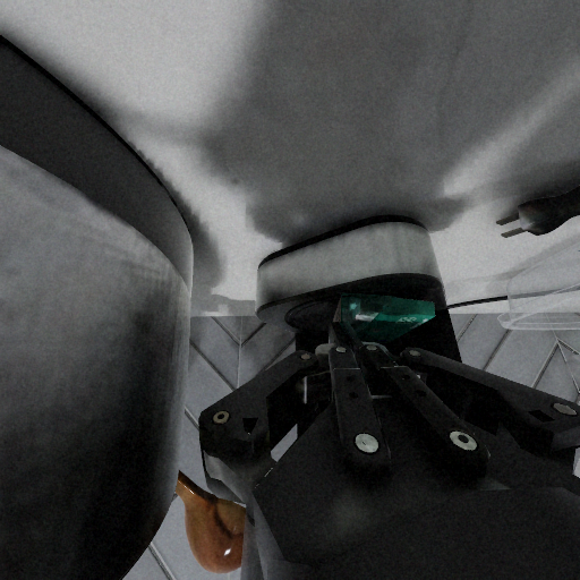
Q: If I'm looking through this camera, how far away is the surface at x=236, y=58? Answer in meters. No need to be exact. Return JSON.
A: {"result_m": 0.09}
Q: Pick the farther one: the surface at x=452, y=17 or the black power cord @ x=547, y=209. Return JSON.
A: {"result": "black power cord @ x=547, y=209"}
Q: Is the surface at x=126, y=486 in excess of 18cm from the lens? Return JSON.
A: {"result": false}
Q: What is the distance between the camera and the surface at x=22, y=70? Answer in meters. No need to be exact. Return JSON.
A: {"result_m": 0.08}
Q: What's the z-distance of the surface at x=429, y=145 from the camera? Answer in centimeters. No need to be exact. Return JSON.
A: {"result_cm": 12}
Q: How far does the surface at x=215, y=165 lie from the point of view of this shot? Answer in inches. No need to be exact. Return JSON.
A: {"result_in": 5}
